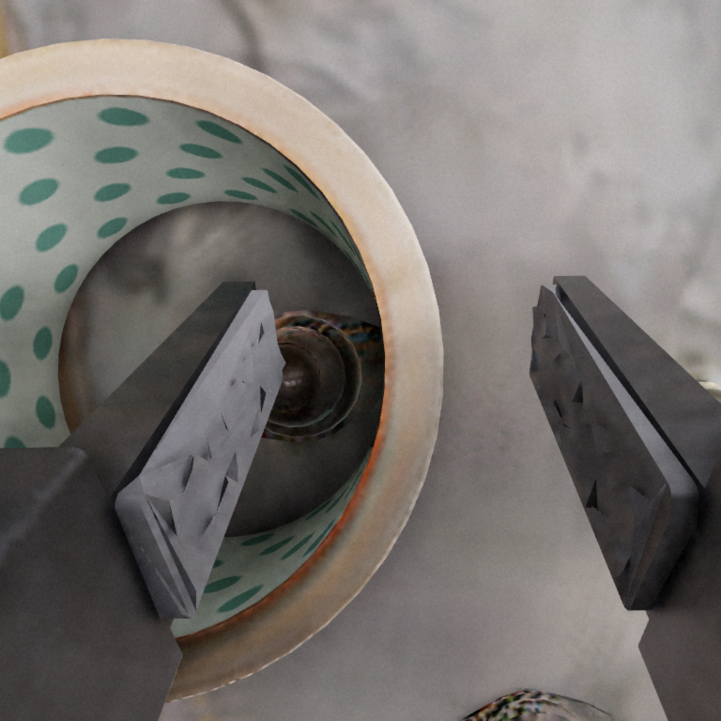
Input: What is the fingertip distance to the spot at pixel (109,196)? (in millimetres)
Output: 70 millimetres
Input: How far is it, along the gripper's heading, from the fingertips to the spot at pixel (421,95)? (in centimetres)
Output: 6.6 centimetres
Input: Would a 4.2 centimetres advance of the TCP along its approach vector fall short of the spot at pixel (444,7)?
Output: Yes
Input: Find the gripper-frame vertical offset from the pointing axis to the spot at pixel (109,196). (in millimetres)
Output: 11 millimetres up
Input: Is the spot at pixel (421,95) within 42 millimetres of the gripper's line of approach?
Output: Yes
